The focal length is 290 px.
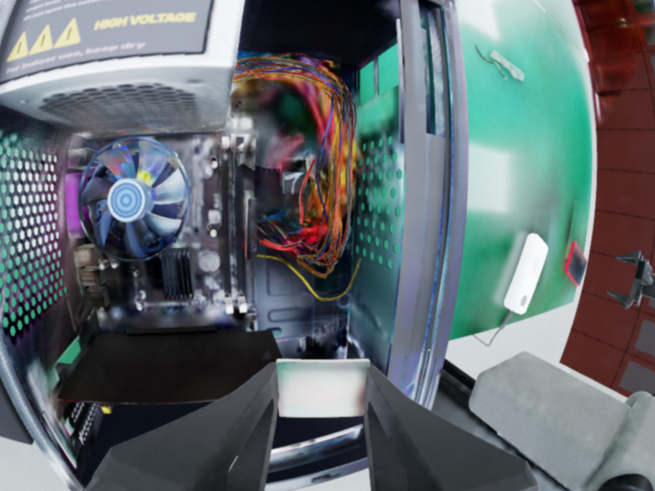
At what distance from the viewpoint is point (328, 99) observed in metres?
0.27

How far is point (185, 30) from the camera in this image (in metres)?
0.09

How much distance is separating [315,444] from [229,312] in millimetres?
134

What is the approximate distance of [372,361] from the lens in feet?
0.89

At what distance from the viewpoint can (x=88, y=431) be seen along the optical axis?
0.14 metres

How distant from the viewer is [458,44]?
13.7cm

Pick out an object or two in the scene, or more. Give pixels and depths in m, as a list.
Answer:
- blue cpu fan cooler (138, 198): 0.166 m
- white power bank (523, 274): 0.443 m
- red phone (574, 263): 0.568 m

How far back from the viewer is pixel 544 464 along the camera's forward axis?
25.4 cm

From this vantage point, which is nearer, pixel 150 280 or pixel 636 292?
pixel 150 280

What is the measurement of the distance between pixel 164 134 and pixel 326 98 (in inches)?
6.44

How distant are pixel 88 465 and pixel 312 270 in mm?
265

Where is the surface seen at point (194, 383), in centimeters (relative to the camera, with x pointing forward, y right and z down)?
(17.4, -9.4, 9.8)

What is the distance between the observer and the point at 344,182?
29.4cm

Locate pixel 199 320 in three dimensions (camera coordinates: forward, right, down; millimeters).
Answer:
(254, -123, 72)

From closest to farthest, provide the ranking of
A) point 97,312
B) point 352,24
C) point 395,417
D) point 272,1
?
1. point 395,417
2. point 272,1
3. point 352,24
4. point 97,312

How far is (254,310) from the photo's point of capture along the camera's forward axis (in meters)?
0.27

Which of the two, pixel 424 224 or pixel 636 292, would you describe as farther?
pixel 636 292

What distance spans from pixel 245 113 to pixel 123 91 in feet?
0.48
